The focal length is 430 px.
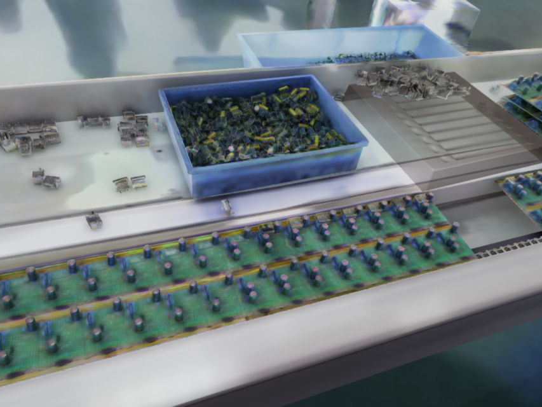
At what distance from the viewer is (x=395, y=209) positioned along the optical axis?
1.493 ft

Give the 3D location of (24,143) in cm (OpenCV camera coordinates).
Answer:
(-25.8, -6.3, 45.8)

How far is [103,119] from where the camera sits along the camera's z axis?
0.500 m

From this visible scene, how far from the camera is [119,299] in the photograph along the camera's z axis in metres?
0.342

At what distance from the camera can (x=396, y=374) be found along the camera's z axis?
111.2 centimetres

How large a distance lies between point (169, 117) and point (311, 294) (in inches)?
9.14

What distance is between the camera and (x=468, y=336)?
0.419 meters

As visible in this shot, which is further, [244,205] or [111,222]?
[244,205]

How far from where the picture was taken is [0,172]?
1.420 feet

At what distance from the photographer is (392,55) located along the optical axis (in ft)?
3.037

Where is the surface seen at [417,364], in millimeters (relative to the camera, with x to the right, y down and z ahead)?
(387, 425, 1137)

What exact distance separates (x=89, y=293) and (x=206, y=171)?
144 mm

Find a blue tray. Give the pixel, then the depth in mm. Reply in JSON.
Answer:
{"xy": [331, 162], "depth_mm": 465}

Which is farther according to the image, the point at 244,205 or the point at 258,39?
the point at 258,39

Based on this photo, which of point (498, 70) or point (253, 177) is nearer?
point (253, 177)

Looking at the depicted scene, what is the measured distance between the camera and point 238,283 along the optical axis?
14.87 inches

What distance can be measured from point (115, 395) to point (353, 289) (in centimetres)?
20.9

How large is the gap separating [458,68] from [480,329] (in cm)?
40.7
